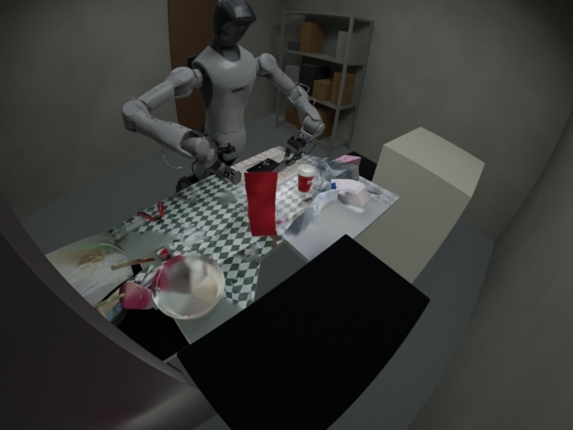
[INFO] the surface at [261, 233] behind the round tapered container @ [181, 290] (depth) (inches): 10
[INFO] the pink cup @ [131, 290] or the white crumpled tissue @ [192, 233] in front: pink cup
[INFO] range to the surface at [348, 46] (inches): 80
[INFO] the red paper carrier bag @ [258, 198] or the surface at [243, 127] nearer camera: red paper carrier bag @ [258, 198]
[INFO] the surface at [459, 111] depth estimate (inches): 74
[INFO] the surface at [207, 115] distance from viewpoint (inches): 48
[INFO] sensor-to-surface at [566, 183] distance (inches): 34
[INFO] the surface at [544, 246] distance from viewpoint (inches): 35
